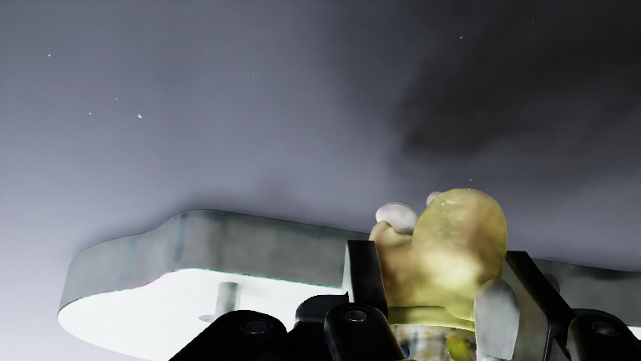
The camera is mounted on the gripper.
Work out how far the surface at [123, 82] is from the camera's viewpoint. No need to be exact. Reply in plain English. -> The depth of the surface at [123, 82] is 16cm.
Work out how far the surface at [192, 302] is from the camera's viewpoint. No need to be exact. Reply in plain English. -> The depth of the surface at [192, 302] is 24cm.
Work out how far the surface at [245, 63] is from the camera's viewpoint. No need to be exact. Reply in plain English. -> The depth of the surface at [245, 63] is 15cm.
Work out how far the surface at [547, 59] is from the camera's viewpoint. No need to be exact. Reply in plain English. -> The depth of the surface at [547, 59] is 14cm.
